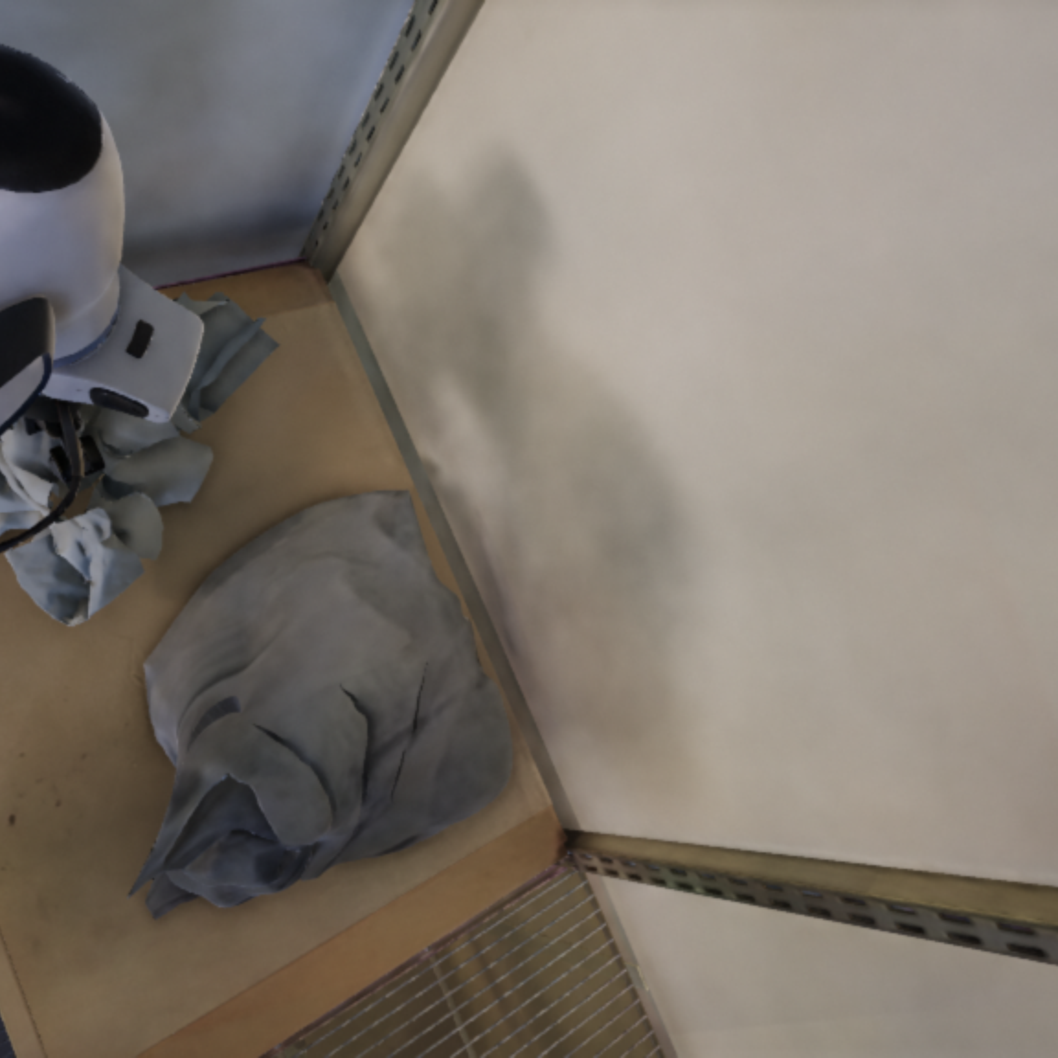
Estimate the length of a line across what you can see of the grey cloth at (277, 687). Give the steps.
True size ≈ 25.1 cm
Endpoints: (233, 556), (337, 864)
Apparent size = √((337 - 233)² + (864 - 556)²) = 325 px
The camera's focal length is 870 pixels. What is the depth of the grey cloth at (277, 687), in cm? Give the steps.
Depth = focal length × true size / apparent size = 870 × 25.1 / 325 = 67.2 cm
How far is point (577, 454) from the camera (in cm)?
63.0
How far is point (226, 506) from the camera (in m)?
0.73
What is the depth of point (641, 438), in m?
0.57
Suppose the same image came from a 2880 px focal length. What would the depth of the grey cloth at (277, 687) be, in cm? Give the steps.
Depth = focal length × true size / apparent size = 2880 × 25.1 / 325 = 222.4 cm
